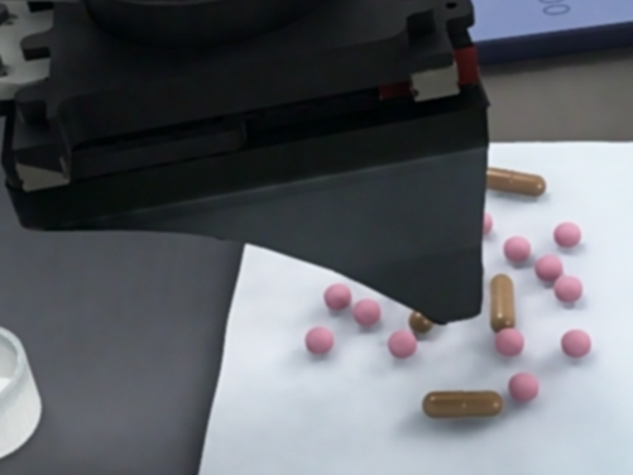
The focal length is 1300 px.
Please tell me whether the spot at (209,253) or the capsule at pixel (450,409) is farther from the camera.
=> spot at (209,253)
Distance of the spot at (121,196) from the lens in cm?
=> 26.8
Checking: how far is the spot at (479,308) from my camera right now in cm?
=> 33.2
